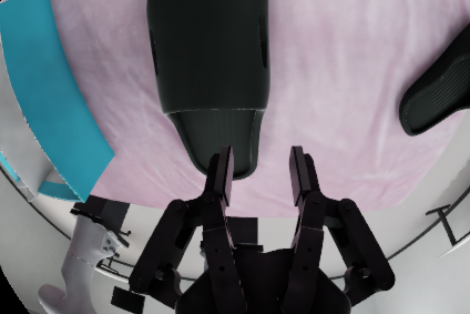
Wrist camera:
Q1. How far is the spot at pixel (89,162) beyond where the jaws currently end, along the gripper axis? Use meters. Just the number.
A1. 0.034

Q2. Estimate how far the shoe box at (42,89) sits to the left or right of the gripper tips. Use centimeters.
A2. 24.9 left

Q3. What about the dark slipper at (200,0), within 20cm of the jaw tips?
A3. Yes.

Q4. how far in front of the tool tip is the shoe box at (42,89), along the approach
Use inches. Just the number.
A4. 1.6

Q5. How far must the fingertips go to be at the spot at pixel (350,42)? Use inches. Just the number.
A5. 5.7

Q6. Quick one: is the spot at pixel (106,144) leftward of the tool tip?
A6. Yes.

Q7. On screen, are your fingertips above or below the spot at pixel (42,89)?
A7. Below.

